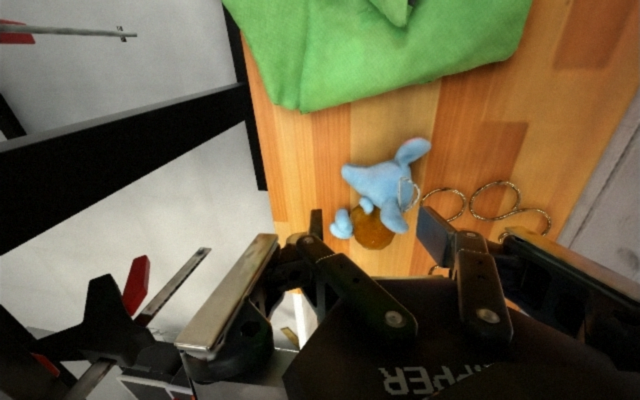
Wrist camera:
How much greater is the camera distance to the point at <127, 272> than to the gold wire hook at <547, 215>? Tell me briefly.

The point at <127, 272> sits 116.7 cm further back.

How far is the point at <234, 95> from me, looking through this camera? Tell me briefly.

That's 60.8 cm.

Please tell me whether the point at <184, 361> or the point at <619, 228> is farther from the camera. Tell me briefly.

The point at <619, 228>.

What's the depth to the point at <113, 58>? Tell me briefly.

78.8 cm, roughly.

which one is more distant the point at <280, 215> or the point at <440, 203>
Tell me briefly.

the point at <280, 215>

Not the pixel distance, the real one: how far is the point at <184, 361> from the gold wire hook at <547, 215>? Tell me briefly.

My estimate is 25.1 cm.

